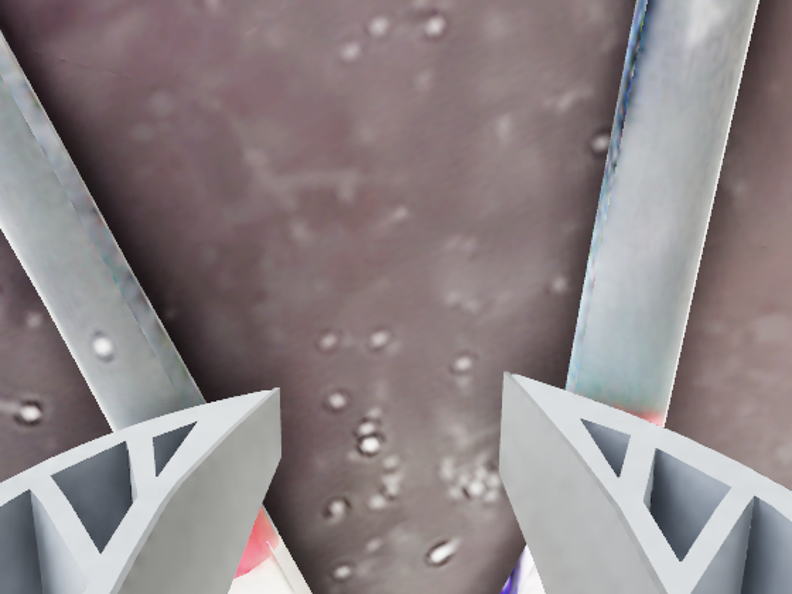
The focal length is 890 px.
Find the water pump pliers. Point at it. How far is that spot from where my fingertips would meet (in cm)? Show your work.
Where the fingertips would meet: at (387, 422), depth ≈ 12.4 cm
Water pump pliers: at (683, 50), depth ≈ 10.2 cm
Forward = object depth − fingertip depth = 10.2 − 12.4 = -2.2 cm
Right of the fingertips ≈ 3.3 cm
Down from the fingertips ≈ -4.7 cm
Total distance = √(forward² + right² + down²) = √((-2.2)² + 3.3² + (-4.7)²) = 6.1 cm
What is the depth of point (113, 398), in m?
0.118
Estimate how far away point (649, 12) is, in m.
0.104
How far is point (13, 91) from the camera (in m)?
0.109
